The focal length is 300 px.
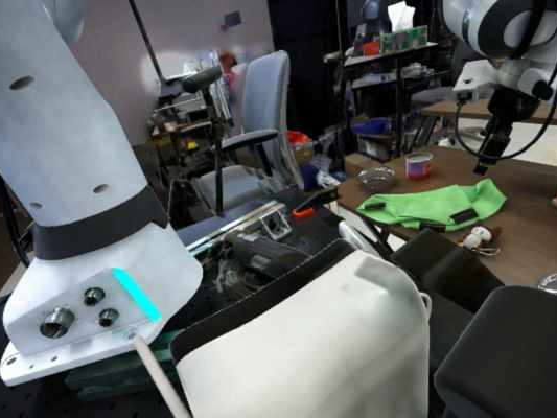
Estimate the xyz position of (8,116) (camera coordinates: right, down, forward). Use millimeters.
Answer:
(-202, -70, 236)

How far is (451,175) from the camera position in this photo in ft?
2.480

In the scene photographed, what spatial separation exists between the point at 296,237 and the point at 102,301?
308 millimetres

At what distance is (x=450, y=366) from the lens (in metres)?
0.097

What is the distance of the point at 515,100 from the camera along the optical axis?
0.474m

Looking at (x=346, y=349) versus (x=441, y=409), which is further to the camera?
(x=441, y=409)

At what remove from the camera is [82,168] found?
0.276 m

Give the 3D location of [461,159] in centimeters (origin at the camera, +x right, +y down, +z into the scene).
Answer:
(52.9, -14.3, 82.3)

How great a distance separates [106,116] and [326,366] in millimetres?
289

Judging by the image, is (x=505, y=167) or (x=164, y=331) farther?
(x=505, y=167)

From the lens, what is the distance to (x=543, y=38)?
0.381 meters

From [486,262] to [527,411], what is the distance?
48.3 centimetres

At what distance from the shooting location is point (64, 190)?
0.276 meters

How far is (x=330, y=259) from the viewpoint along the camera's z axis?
0.236m

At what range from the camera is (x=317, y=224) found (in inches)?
21.95

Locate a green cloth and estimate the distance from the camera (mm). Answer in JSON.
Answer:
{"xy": [434, 209], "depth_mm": 618}

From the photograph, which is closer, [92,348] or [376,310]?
[376,310]

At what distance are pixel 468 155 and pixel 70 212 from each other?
0.944m

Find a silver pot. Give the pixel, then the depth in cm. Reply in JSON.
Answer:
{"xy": [379, 178], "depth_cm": 83.8}
